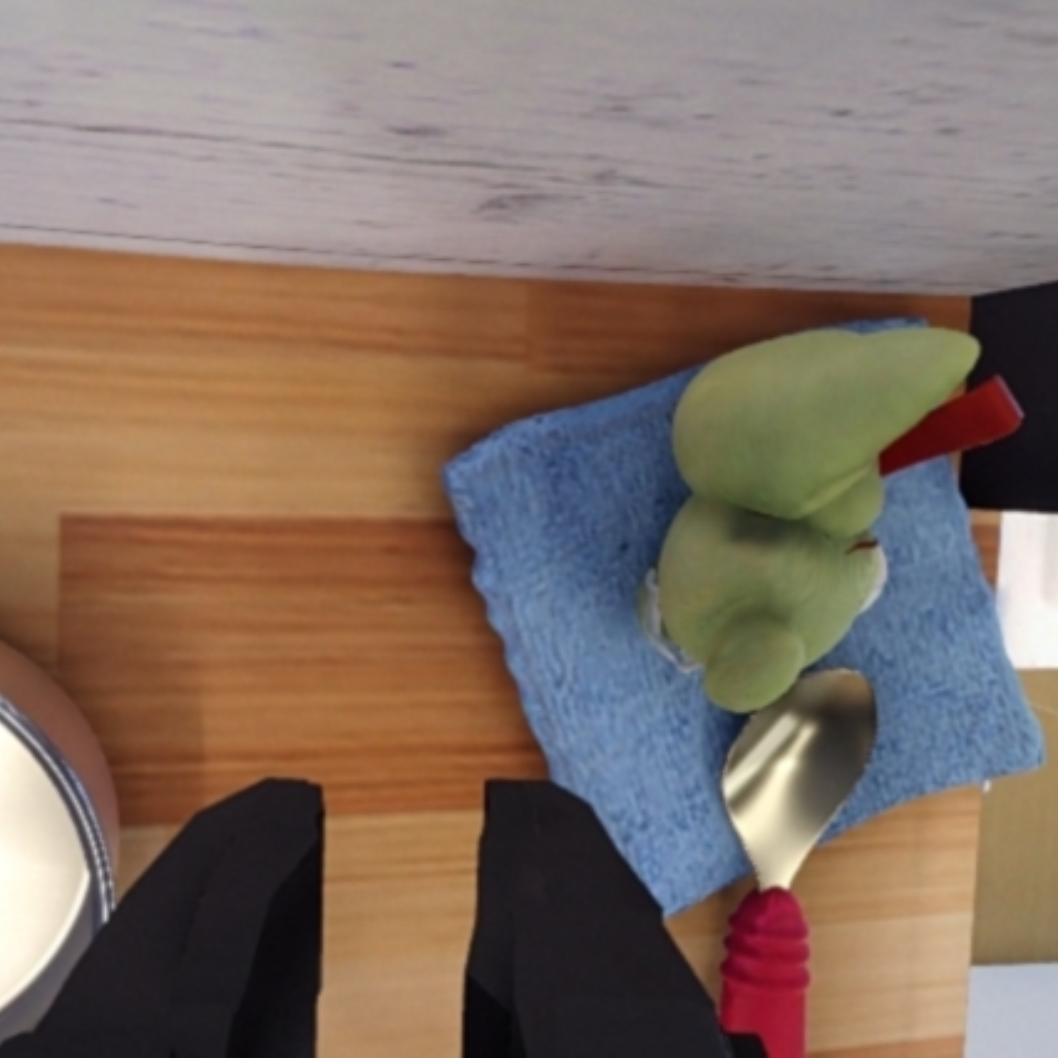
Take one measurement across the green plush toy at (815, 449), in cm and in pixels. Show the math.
True size ≈ 6.8 cm
Edge pixels: (654, 645), (916, 328)
Apparent size = √((916 − 654)² + (645 − 328)²) = 411 px
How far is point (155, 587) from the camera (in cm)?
15.5
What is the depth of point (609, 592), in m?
0.162
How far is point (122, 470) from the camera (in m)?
0.153
